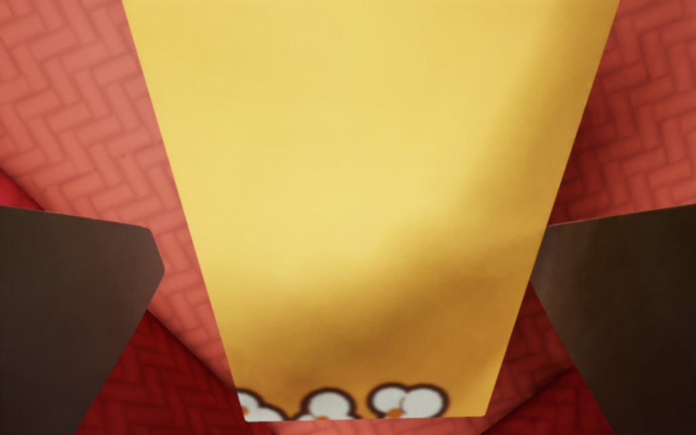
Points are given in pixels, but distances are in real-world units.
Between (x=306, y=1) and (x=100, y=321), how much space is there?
0.056 m

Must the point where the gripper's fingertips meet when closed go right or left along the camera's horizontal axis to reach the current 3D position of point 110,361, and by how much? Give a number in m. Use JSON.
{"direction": "left", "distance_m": 0.038}

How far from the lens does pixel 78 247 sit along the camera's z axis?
0.057 metres

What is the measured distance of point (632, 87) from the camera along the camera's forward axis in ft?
0.426

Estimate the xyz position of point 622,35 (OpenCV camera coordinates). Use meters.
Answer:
(0.086, -0.057, 0.127)

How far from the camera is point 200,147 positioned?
0.207 feet

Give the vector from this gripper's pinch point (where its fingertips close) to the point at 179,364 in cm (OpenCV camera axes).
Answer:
(-5.7, 4.5, 5.9)

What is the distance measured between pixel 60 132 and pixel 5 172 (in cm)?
2.4

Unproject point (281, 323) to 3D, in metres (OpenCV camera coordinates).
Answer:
(-0.013, 0.020, 0.078)

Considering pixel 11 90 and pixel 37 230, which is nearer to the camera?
pixel 37 230

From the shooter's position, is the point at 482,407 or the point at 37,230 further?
the point at 482,407

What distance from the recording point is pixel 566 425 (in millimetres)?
135

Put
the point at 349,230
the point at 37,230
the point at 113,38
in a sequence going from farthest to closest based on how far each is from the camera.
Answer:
the point at 113,38 → the point at 349,230 → the point at 37,230

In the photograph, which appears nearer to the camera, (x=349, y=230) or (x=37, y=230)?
(x=37, y=230)

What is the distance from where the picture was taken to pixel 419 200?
6.8cm

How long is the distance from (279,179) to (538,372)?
0.444 ft

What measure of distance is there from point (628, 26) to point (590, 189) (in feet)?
0.170

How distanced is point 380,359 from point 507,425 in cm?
10.0

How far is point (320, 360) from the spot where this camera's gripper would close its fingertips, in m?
0.023

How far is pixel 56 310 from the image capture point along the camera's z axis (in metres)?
0.053

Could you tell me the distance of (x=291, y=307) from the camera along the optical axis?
76 mm

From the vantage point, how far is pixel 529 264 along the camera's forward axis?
0.074 metres

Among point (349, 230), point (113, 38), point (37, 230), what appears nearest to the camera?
point (37, 230)

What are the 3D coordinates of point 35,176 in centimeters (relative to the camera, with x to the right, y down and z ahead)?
(-10.4, -1.4, 13.5)

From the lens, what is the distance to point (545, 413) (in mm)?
143

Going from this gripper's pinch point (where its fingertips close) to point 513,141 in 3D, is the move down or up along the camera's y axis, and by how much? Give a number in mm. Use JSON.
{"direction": "up", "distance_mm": 18}

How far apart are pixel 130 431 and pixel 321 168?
9.5 cm
